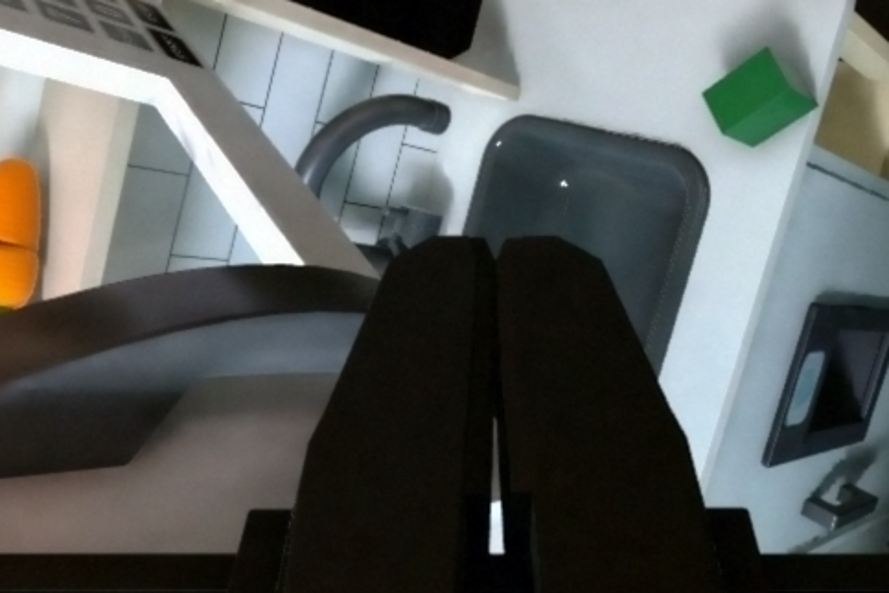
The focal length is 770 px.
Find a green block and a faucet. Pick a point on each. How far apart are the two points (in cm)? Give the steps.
Green block: at (783, 94), depth ~ 36.2 cm
Faucet: at (391, 111), depth ~ 45.4 cm
Difference across the image ~ 19.8 cm
Depth difference = 45.4 - 36.2 = 9.2 cm
Distance = sqrt(difference across the image**2 + depth difference**2) = sqrt(19.8**2 + 9.2**2) = 21.8 cm
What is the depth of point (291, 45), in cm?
47.4
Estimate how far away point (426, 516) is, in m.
0.060
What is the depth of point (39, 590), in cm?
6.5
